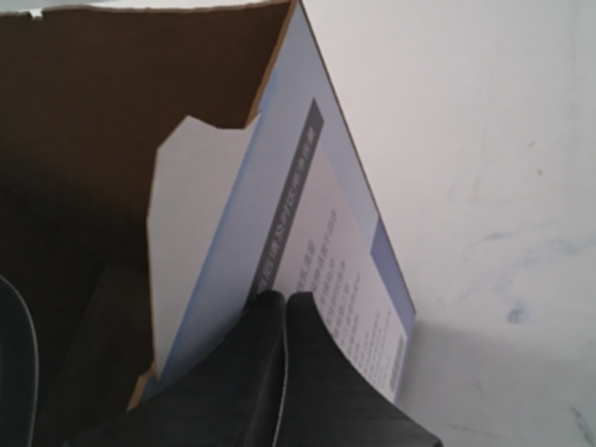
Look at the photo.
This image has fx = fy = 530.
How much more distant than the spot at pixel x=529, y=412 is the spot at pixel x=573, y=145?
6.0 cm
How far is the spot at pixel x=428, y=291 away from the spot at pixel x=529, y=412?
8.4 cm
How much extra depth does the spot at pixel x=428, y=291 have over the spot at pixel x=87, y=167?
6.2 cm
